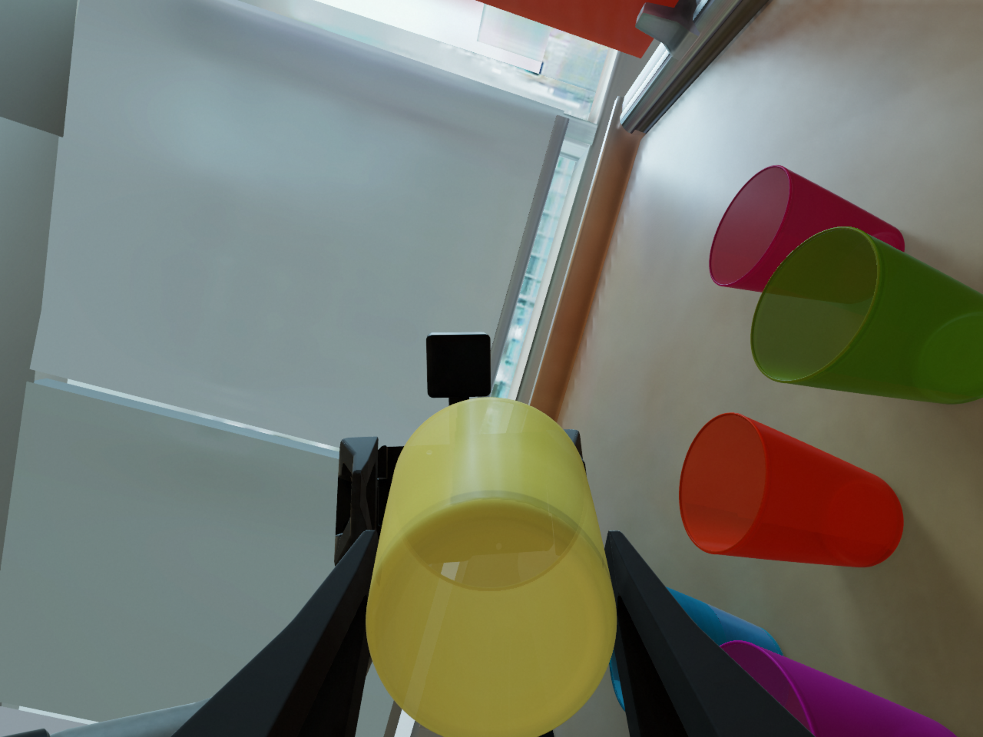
fingertip-to-green plastic cup at pixel 847,279 distance (centimetres) ... 24.4
the red plastic cup at pixel 813,507 lateral offset from jaws (centimetres) ... right 15.3
